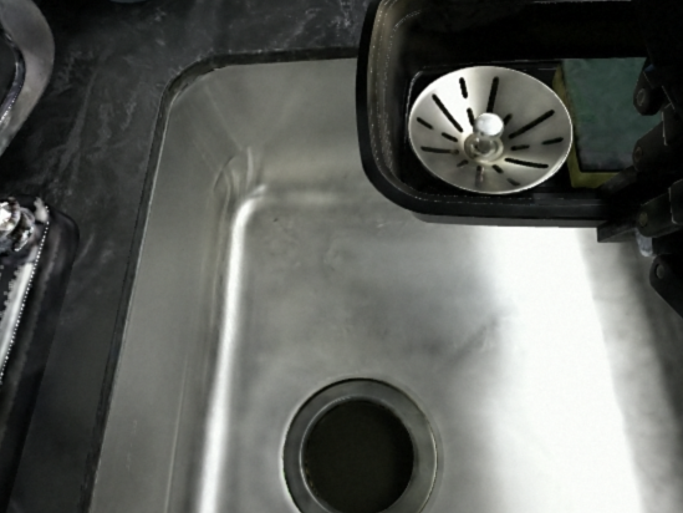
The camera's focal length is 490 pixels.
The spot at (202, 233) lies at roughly 41.7 centimetres from the camera.
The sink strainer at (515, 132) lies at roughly 26.4 centimetres from the camera.
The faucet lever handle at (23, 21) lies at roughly 25.2 centimetres from the camera.
